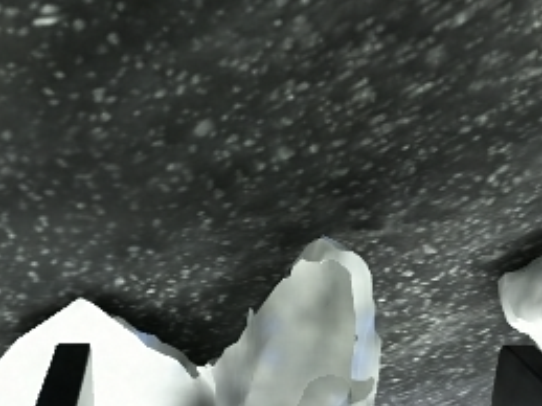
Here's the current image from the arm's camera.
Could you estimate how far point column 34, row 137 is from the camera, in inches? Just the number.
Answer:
5.7
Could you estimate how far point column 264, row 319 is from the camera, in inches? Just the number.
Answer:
5.1
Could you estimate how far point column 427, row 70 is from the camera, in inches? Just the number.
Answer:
5.9
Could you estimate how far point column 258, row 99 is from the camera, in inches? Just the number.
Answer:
5.8
